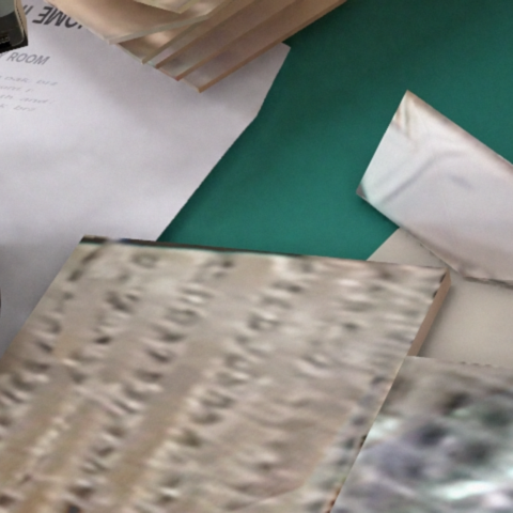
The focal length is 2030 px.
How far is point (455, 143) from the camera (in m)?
0.88
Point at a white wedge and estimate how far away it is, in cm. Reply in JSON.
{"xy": [475, 206], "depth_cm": 86.4}
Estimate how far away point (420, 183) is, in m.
0.89
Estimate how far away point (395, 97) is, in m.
0.97
